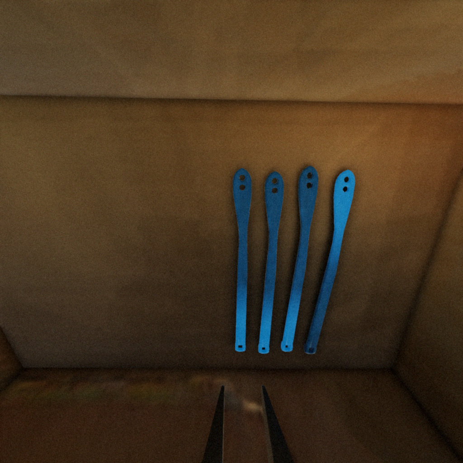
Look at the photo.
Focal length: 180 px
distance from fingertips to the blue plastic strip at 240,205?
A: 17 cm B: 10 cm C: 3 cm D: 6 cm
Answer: B
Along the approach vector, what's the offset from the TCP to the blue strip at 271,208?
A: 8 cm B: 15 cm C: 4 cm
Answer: C
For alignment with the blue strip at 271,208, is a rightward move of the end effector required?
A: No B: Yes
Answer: B
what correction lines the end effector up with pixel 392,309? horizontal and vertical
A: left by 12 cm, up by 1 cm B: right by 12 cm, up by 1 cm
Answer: B
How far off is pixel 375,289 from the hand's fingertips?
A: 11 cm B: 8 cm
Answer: A
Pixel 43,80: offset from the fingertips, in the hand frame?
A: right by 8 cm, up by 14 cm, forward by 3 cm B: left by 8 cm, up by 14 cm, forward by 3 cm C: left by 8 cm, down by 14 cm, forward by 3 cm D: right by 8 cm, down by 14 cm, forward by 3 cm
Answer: B
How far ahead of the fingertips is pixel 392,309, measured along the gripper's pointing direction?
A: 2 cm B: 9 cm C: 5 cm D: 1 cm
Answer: C
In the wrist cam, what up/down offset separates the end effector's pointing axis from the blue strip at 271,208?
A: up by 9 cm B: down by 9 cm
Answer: A
